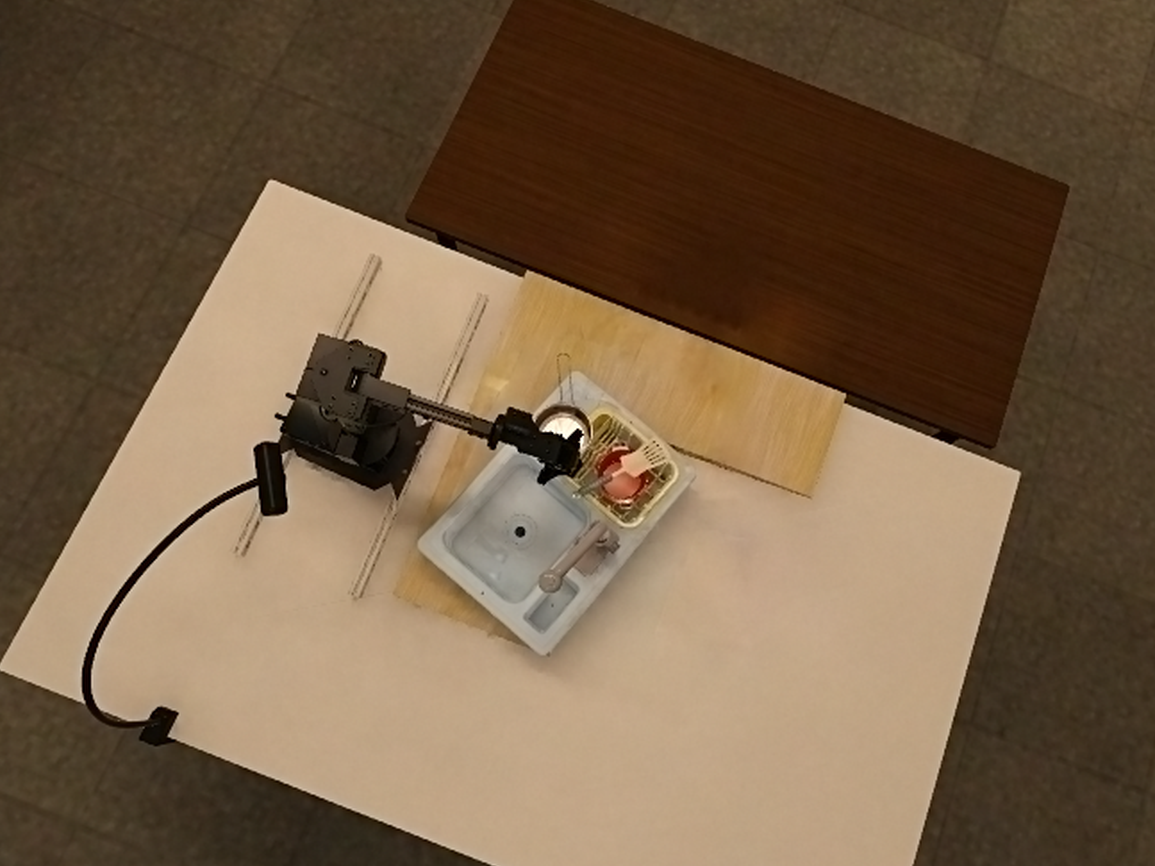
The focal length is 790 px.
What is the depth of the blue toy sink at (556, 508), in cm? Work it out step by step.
Physical span ~ 27.6 cm
Edge pixels: (495, 455), (622, 566)
Span in the image = sqrt((622 - 495)**2 + (566 - 455)**2) = 169 px
Depth = focal length * physical span / span in the image = 790 * 27.6 / 169 = 129.0 cm
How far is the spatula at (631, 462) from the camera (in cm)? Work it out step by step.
Physical span ~ 17.6 cm
Edge pixels: (571, 493), (665, 446)
Span in the image = sqrt((665 - 571)**2 + (493 - 446)**2) = 105 px
Depth = focal length * physical span / span in the image = 790 * 17.6 / 105 = 132.4 cm
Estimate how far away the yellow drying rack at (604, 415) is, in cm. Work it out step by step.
Physical span ~ 14.4 cm
Edge pixels: (568, 483), (625, 419)
Span in the image = sqrt((625 - 568)**2 + (483 - 419)**2) = 86 px
Depth = focal length * physical span / span in the image = 790 * 14.4 / 86 = 132.3 cm
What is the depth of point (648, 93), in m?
1.584
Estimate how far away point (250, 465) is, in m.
1.354
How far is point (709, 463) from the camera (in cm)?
141.5
